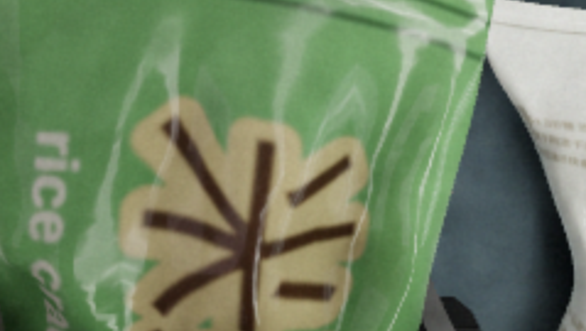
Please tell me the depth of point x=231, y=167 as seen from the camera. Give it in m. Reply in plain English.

0.152 m, roughly.

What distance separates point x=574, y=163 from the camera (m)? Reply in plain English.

It's roughly 0.240 m from the lens.

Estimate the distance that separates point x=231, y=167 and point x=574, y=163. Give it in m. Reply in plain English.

Best guess: 0.118 m.

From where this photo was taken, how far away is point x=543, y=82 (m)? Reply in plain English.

About 0.246 m from the camera.

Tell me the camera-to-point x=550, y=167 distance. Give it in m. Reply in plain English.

Somewhere near 0.248 m.

